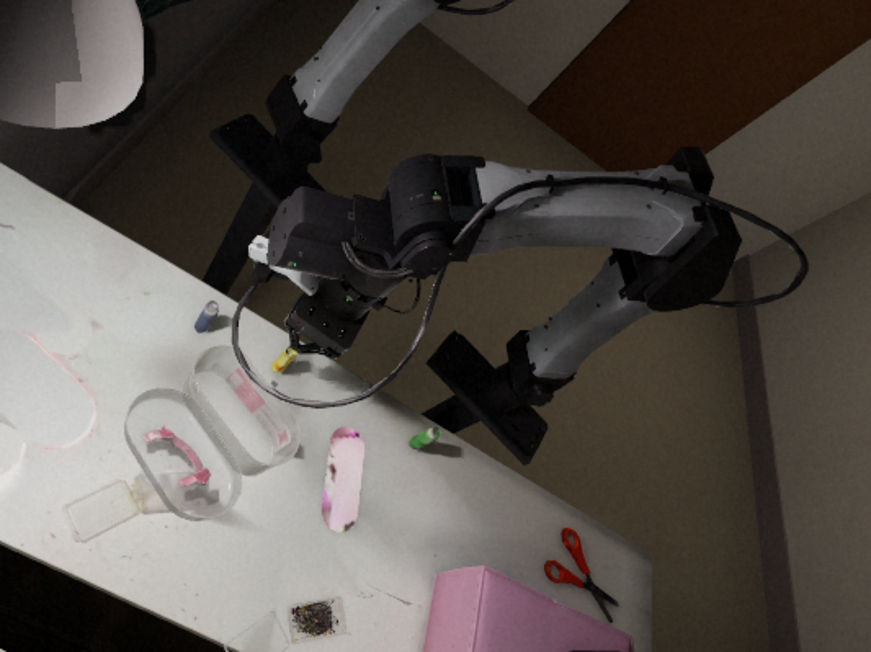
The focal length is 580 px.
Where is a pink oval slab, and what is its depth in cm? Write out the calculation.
Location: (340, 491)
Endpoints: (337, 532), (349, 426)
Size in pixels = √((349 − 337)² + (532 − 426)²) = 107 px
Physical size ≈ 13.1 cm
Distance = focal length × physical size ÷ size in pixels = 580 × 13.1 ÷ 107 = 71.0 cm
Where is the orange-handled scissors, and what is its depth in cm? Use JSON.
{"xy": [577, 548], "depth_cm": 82.9}
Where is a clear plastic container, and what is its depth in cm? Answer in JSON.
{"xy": [216, 432], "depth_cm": 60.5}
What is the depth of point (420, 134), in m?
2.431
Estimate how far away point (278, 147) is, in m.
0.795
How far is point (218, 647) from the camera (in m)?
1.274
